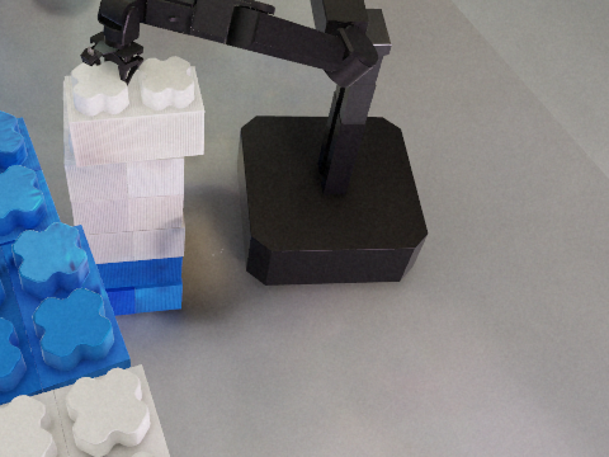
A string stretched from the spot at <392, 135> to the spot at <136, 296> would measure 1.1 m.
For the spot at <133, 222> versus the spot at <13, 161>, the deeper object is the spot at <133, 222>.
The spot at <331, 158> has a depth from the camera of 2.5 m.
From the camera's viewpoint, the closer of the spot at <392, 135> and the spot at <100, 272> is the spot at <100, 272>.
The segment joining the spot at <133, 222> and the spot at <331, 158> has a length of 0.7 m.
